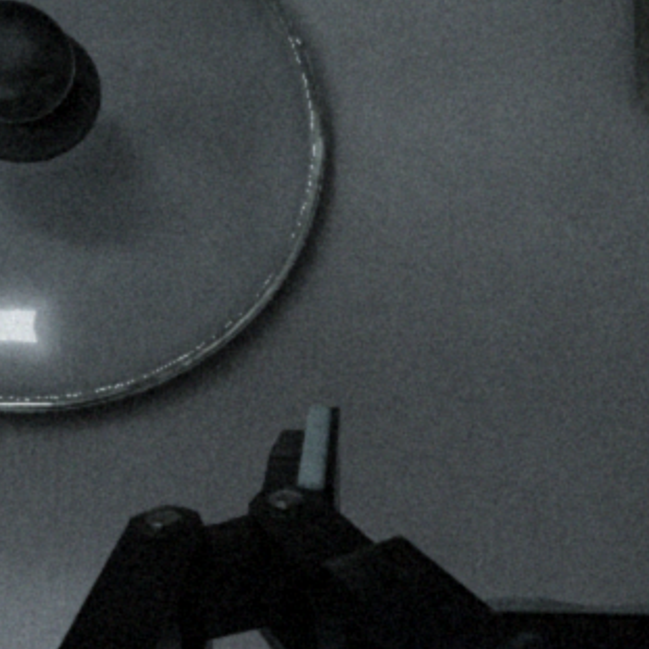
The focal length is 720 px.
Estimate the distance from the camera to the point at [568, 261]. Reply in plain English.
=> The z-distance from the camera to the point at [568, 261] is 13.8 in.
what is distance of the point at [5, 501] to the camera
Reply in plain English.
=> The point at [5, 501] appears at a camera distance of 11.2 in.
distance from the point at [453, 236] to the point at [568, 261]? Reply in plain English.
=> As the crow flies, the point at [453, 236] to the point at [568, 261] is 2.3 in.
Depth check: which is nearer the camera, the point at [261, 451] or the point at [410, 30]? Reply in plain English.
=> Of the point at [261, 451] and the point at [410, 30], the one in front from the camera's view is the point at [261, 451].
